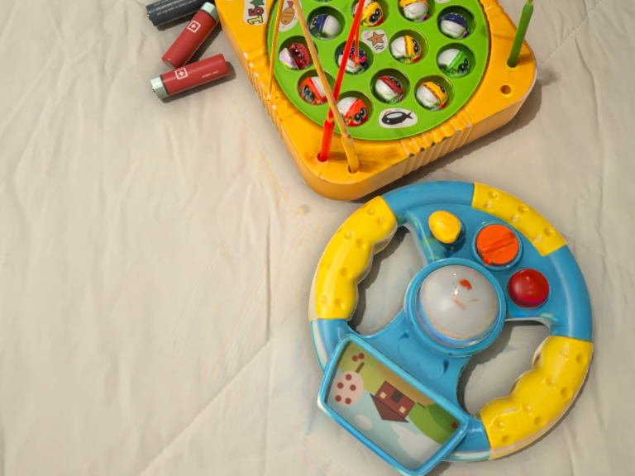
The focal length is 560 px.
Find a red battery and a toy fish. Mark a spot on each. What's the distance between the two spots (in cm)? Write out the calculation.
Red battery: pixel (183, 78), depth ≈ 36.1 cm
Toy fish: pixel (448, 60), depth ≈ 34.2 cm
Offset across the image ≈ 16.5 cm
Depth offset = 36.1 - 34.2 = 1.9 cm
Total distance = √(offset across the image² + depth offset²) = √(16.5² + 1.9²) = 16.6 cm
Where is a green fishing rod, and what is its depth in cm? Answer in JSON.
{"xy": [528, 4], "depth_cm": 29.4}
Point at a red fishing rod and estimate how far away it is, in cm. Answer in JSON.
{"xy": [350, 40], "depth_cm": 21.9}
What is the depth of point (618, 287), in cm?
34.2
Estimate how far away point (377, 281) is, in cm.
34.3
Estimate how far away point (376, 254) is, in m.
0.347
